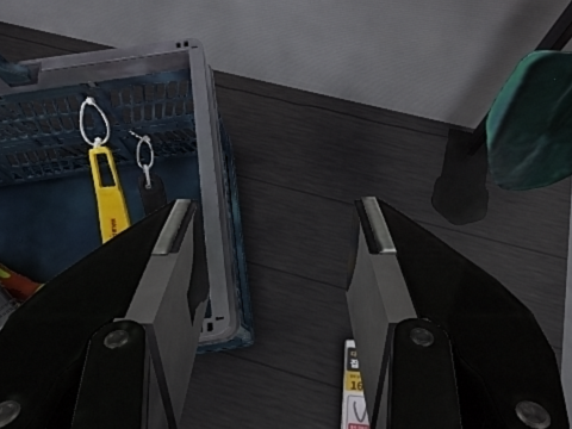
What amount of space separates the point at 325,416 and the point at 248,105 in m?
0.307

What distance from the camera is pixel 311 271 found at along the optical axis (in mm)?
376

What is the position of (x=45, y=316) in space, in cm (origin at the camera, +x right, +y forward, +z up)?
(-3.6, 6.2, -1.5)

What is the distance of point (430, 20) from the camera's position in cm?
31.8

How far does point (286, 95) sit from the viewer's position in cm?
44.2

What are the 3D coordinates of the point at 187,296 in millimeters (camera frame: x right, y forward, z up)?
(-20, 83, -16)

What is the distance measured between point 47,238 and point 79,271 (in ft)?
1.213

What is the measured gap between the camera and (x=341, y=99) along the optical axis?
1.438 feet

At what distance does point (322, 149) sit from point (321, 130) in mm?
22

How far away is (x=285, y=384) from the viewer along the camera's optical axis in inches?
13.51

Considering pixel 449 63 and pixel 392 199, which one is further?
pixel 392 199

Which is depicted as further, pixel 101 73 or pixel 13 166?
pixel 13 166

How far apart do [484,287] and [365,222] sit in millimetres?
26

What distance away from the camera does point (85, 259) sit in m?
0.074

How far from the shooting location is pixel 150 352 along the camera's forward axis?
0.211 feet

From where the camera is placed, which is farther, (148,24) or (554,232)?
(148,24)

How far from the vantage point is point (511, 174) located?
0.226 meters
